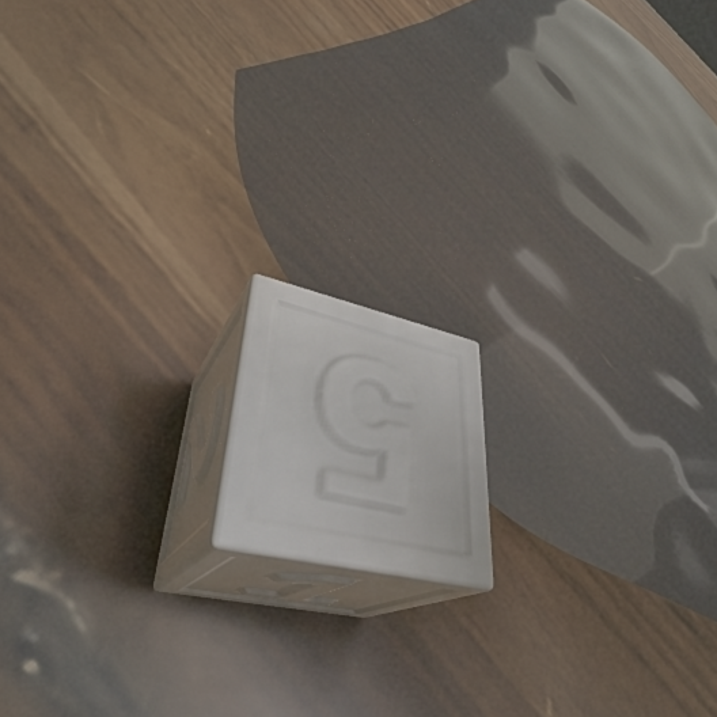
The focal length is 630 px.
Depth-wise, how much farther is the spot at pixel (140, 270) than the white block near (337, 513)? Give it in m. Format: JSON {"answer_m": 0.061}
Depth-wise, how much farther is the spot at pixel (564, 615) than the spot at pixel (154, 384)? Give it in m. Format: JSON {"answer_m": 0.024}
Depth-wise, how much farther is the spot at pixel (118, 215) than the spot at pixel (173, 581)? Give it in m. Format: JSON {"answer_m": 0.049}
